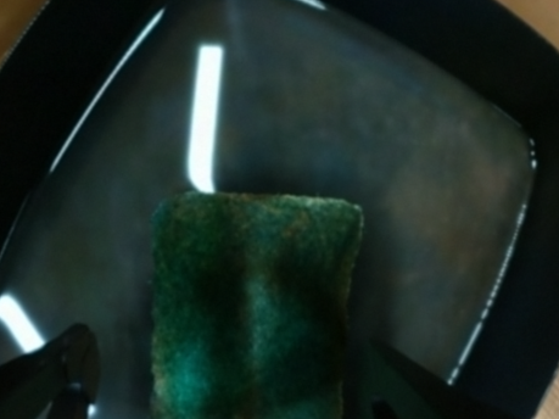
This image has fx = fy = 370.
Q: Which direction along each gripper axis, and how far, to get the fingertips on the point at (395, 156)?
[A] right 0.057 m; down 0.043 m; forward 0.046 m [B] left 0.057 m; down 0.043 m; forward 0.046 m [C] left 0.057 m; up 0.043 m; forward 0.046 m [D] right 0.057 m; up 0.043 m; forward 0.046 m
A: D
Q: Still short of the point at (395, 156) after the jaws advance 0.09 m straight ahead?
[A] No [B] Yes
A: A
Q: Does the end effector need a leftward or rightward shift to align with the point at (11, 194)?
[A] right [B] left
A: B
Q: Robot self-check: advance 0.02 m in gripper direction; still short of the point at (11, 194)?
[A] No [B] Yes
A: B
